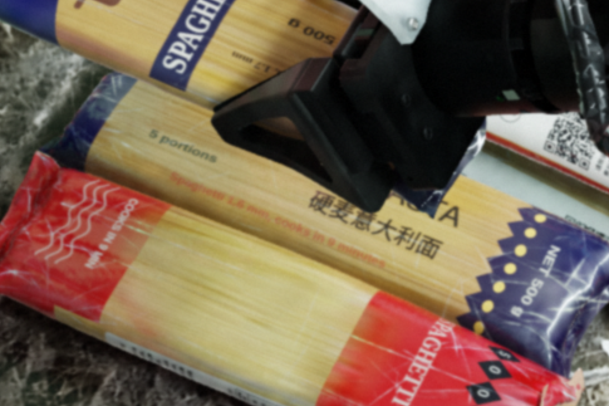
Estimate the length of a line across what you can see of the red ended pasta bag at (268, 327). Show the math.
True span ≈ 7.2 cm
Opposite edges: (240, 399), (299, 253)
Apparent span = sqrt((299 - 240)^2 + (399 - 253)^2) = 157 px
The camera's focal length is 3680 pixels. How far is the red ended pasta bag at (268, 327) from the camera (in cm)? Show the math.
Depth = focal length * true span / apparent span = 3680 * 7.2 / 157 = 168.8 cm
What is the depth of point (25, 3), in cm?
149.9
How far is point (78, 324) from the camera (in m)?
1.624
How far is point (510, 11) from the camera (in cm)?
138.5
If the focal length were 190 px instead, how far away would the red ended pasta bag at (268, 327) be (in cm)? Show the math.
Depth = focal length * true span / apparent span = 190 * 7.2 / 157 = 8.7 cm
